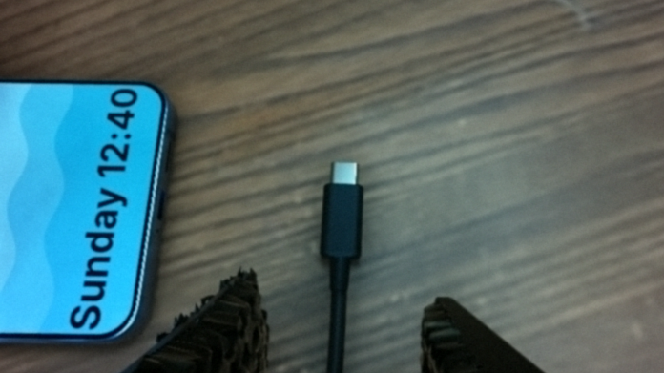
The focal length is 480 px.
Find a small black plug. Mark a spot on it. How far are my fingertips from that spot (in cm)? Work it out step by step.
Where the fingertips would meet: pixel (354, 321), depth ≈ 8.8 cm
Small black plug: pixel (346, 189), depth ≈ 13.3 cm
Ahead = object depth - fingertip depth = 13.3 - 8.8 = 4.5 cm
Right of the fingertips ≈ -0.3 cm
Down from the fingertips ≈ -2.7 cm
Straight-line distance = √(ahead² + right² + down²) = √(4.5² + (-0.3)² + (-2.7)²) = 5.3 cm
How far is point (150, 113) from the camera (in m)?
0.138
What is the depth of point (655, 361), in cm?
12.8
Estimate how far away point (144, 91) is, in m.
0.140
